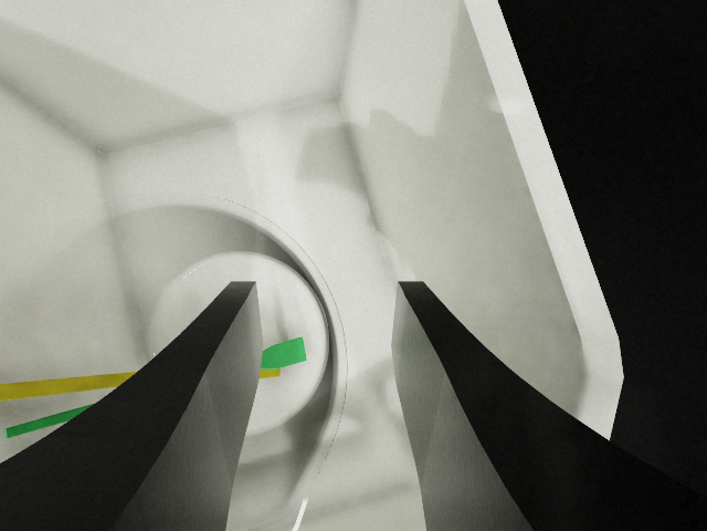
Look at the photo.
What's farther from the viewpoint: the green stick @ (278, 351) or the yellow stick @ (94, 381)? Use a full sentence.
=> Of the green stick @ (278, 351) and the yellow stick @ (94, 381), the more distant from the viewpoint is the green stick.
Which of point (698, 68) and point (414, 319) is at the front, depth-wise? Tell me briefly.
=> Depth-wise, of point (698, 68) and point (414, 319), the nearer is point (414, 319).
Depth check: which is nearer the camera, point (483, 135) or point (144, 152)? Use a full sentence.
=> Between point (144, 152) and point (483, 135), the nearer to the camera turns out to be point (483, 135).
How far is point (597, 155) from me, looking through this camera? Tell me briefly.
=> The z-distance from the camera to point (597, 155) is 21.6 cm.
Could you estimate how far point (333, 197) is from the camera? Use a full sentence.
=> Seen from the camera, point (333, 197) lies at a depth of 19.9 cm.
Range to point (669, 381)? Tell me briefly.
=> Measured from the camera, point (669, 381) is 20.3 cm away.
